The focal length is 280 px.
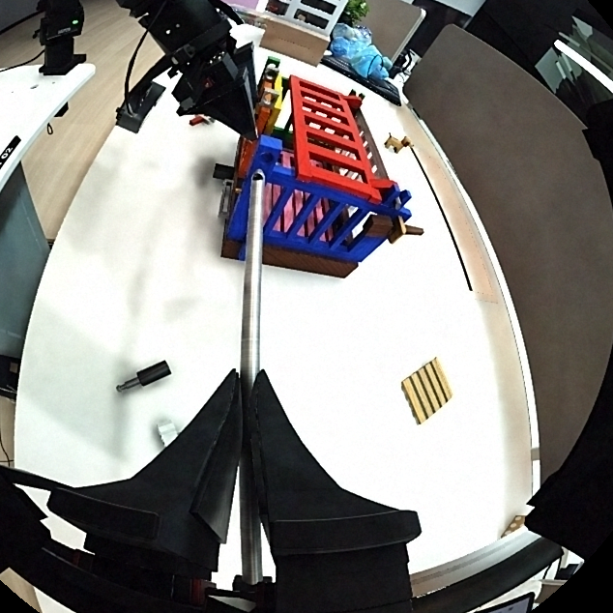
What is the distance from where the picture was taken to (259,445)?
0.231 feet

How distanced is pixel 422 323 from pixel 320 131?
0.843 ft

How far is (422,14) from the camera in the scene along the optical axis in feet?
1.895

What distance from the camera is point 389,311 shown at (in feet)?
1.076

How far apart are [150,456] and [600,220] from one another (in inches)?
26.20

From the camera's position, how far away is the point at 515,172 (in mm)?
432

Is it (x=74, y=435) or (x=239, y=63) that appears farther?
(x=239, y=63)

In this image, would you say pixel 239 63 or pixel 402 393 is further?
pixel 402 393

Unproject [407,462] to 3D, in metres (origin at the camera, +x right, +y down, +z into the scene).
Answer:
(0.110, 0.169, 0.264)

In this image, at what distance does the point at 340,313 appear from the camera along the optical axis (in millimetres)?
297

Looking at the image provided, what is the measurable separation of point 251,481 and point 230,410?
0.032 meters

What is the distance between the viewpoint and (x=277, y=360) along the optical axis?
25.0 centimetres

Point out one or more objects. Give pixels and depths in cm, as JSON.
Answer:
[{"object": "brown container", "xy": [301, 50], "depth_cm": 53.7}, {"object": "roof", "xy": [357, 165], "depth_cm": 20.9}]

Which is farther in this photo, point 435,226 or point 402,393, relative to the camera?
point 435,226

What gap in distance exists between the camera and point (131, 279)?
216 millimetres

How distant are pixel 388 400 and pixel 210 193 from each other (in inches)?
11.63

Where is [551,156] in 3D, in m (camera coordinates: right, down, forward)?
(0.481, -0.267, 0.347)

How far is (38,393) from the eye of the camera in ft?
0.481
